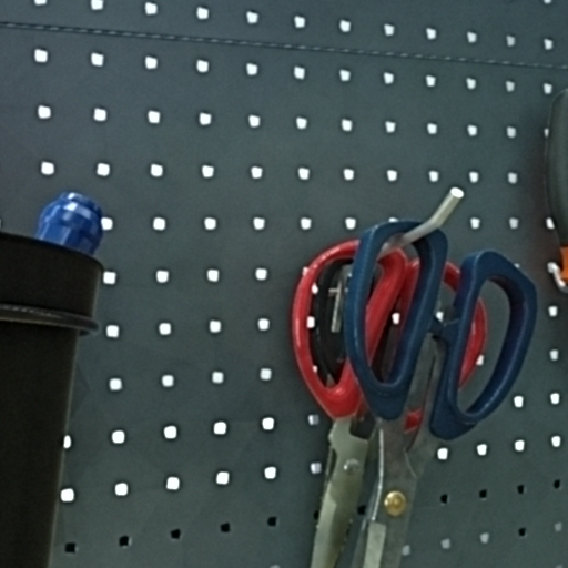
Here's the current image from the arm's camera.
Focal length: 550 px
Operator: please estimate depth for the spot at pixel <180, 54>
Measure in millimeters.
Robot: Somewhere near 273 mm.
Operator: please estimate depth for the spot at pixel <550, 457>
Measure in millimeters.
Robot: Somewhere near 332 mm.
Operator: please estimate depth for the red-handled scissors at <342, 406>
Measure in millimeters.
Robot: Somewhere near 249 mm.
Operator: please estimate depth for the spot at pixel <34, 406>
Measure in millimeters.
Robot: Somewhere near 145 mm.
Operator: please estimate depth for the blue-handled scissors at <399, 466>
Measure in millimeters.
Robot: Somewhere near 218 mm.
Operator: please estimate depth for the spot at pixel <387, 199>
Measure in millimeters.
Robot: Somewhere near 308 mm.
